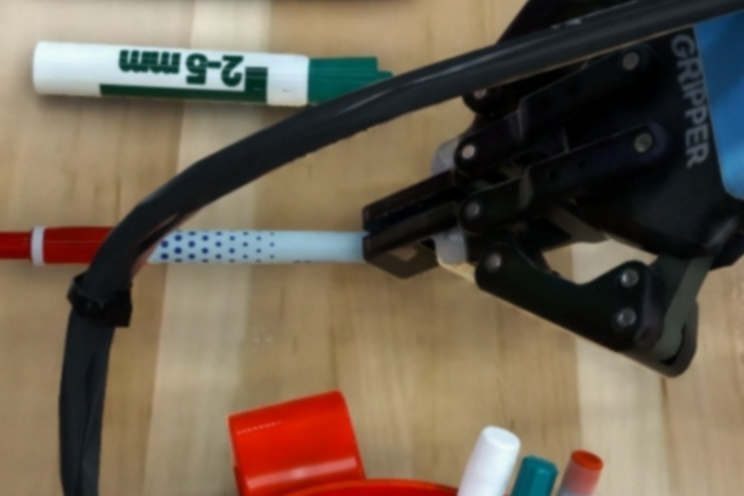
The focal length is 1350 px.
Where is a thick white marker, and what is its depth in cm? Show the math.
Position in the image: (113, 64)
Endpoints: (32, 67), (307, 80)
Size in pixels = sqrt((307 - 32)^2 + (80 - 67)^2) = 275 px
Real size: about 9.0 cm
Depth = focal length * real size / size in pixels = 1350 * 9.0 / 275 = 44.2 cm
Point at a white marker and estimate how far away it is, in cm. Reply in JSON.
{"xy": [485, 479], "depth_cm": 30.8}
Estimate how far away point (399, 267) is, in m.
0.41
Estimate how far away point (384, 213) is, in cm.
40.5
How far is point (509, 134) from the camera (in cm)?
38.0
